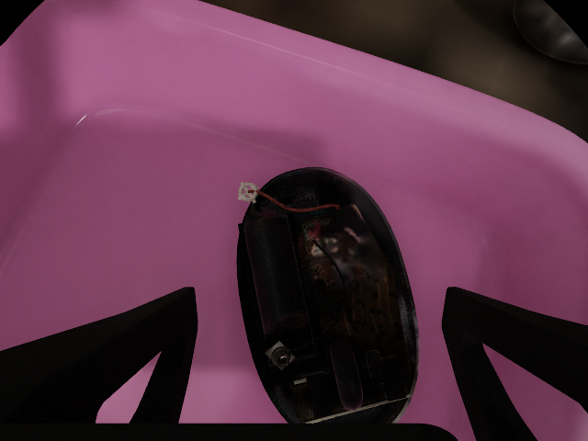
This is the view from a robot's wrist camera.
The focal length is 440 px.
Is the spot at (472, 73) more remote from the camera than the spot at (469, 349)?
Yes

Work out how far the spot at (398, 285) is from the camera's viewpoint. (in centimeters)
15.2

What is the distance between the camera and the spot at (344, 183)? (in centimeters)
15.6

What's farther from the viewpoint: the spot at (582, 368) or the spot at (133, 28)?
spot at (133, 28)

At what distance from the camera does the spot at (469, 410) appear? (in centimeters)
11.2

Determine the distance from the spot at (469, 410) to the spot at (472, 73). (in centimeters)
12.5

